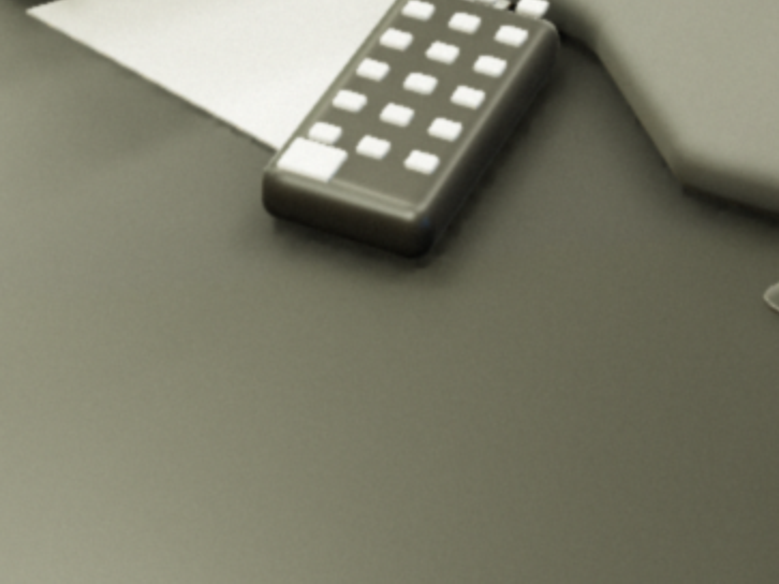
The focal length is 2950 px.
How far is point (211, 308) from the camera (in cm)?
65.3
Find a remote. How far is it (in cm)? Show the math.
Location: (400, 194)
Opposite edges: (345, 66), (488, 163)
Size in the image = √((488 - 345)² + (163 - 66)²) = 173 px
Physical size ≈ 4.2 cm
Depth = focal length · physical size / size in the image = 2950 · 4.2 / 173 = 71.6 cm
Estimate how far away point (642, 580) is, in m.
0.575
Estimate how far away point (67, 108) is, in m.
0.719
